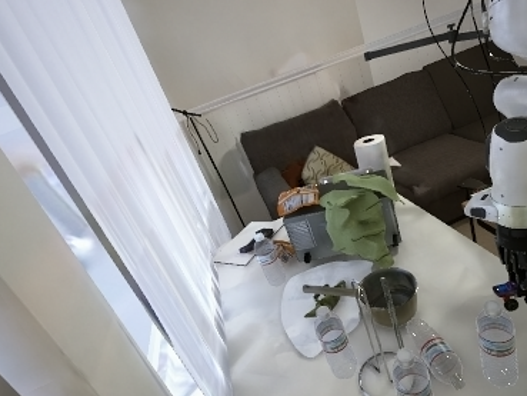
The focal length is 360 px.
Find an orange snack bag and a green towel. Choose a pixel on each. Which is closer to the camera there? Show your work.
Orange snack bag: pixel (297, 198), depth ≈ 121.6 cm
Green towel: pixel (359, 228), depth ≈ 108.2 cm
Comparison: 108.2 < 121.6
Closer: green towel
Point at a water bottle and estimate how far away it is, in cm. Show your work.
Pixel: (446, 358)
Opposite edges: (413, 317), (460, 388)
Size in pixels = √((460 − 413)² + (388 − 317)²) = 85 px
Physical size ≈ 17.9 cm
Depth = focal length × physical size ÷ size in pixels = 360 × 17.9 ÷ 85 = 75.8 cm
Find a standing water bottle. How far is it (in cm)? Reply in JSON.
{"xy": [500, 345], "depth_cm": 65.0}
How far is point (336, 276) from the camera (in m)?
1.126
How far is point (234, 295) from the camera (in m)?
1.242
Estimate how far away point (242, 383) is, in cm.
90.9
